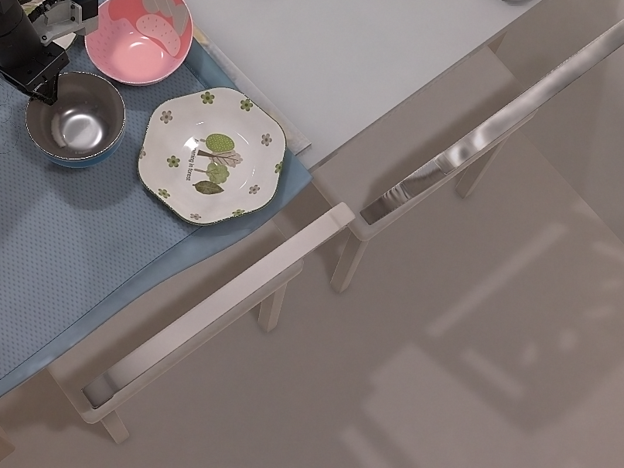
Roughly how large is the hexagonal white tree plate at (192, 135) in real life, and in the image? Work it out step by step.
Real size ≈ 19.8 cm
Edge pixels: (156, 107), (268, 203)
Size in pixels = √((268 − 156)² + (203 − 107)²) = 148 px
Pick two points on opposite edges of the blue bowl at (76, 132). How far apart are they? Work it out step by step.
Real size ≈ 12.2 cm
Edge pixels: (38, 150), (117, 90)
Size in pixels = √((117 − 38)² + (150 − 90)²) = 99 px
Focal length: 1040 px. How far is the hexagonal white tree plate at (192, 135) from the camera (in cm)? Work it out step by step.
Distance = focal length × real size / size in pixels = 1040 × 19.8 / 148 = 139.1 cm
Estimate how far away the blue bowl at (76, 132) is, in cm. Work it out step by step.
Distance = focal length × real size / size in pixels = 1040 × 12.2 / 99 = 128.2 cm
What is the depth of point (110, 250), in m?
1.33
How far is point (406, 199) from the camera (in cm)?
150.6
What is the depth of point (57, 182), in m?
1.35
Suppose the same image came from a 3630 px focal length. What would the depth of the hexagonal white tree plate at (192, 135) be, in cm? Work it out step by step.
Distance = focal length × real size / size in pixels = 3630 × 19.8 / 148 = 485.6 cm
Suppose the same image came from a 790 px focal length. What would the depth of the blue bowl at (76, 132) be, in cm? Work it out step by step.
Distance = focal length × real size / size in pixels = 790 × 12.2 / 99 = 97.4 cm
